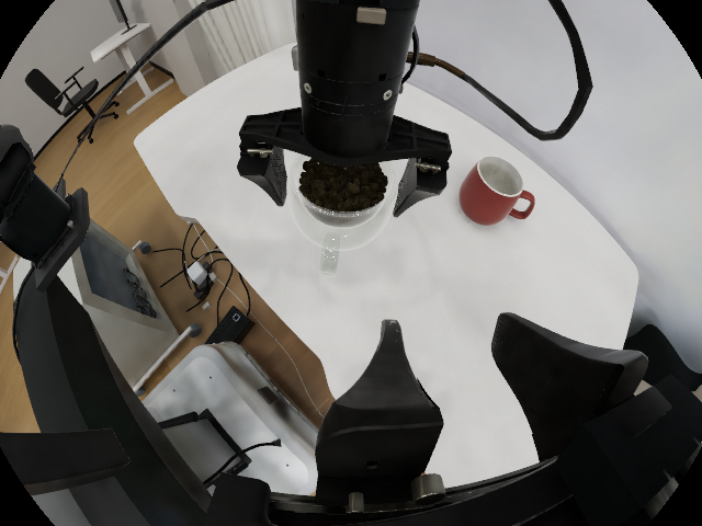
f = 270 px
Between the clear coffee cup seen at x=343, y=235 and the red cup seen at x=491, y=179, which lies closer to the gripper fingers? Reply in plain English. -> It's the clear coffee cup that's closer.
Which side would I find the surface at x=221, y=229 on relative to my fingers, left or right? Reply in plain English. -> Left, that's it.
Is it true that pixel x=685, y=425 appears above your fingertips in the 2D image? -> No.
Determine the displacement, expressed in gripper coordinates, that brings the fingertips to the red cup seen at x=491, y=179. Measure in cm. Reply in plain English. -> You'd move 20.3 cm right, 7.6 cm up and 33.7 cm forward.
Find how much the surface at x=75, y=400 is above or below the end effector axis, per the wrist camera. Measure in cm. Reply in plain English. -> Target offset 13.0 cm down.
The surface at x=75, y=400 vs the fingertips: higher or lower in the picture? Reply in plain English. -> In the picture, the surface at x=75, y=400 appears lower than the fingertips.
